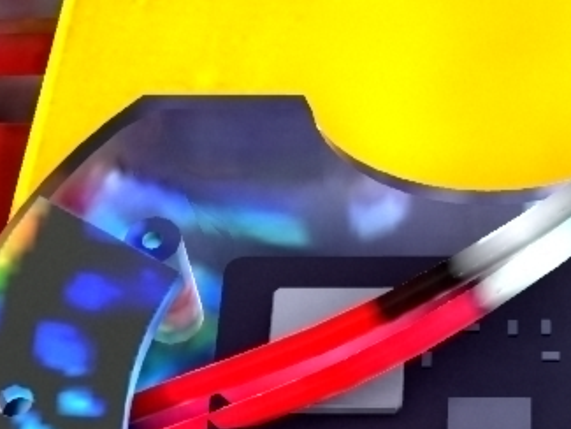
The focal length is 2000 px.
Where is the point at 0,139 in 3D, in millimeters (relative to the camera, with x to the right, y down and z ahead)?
(-78, -21, 552)

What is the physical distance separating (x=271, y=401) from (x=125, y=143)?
3.5cm

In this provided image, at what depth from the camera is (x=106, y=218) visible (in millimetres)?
216

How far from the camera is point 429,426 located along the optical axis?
0.193 m

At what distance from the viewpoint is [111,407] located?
0.190 metres

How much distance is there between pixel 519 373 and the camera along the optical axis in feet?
0.642

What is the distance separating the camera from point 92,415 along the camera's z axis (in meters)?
0.190

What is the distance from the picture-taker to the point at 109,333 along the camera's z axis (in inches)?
7.67

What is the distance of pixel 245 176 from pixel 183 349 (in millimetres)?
22

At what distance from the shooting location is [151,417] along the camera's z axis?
0.662 feet

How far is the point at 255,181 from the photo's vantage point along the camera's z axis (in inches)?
8.66

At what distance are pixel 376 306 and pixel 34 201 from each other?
0.135 feet

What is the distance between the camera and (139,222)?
0.699 feet

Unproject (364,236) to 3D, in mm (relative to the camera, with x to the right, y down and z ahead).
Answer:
(9, 2, 227)

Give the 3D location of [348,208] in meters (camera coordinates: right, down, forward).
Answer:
(0.007, -0.001, 0.223)
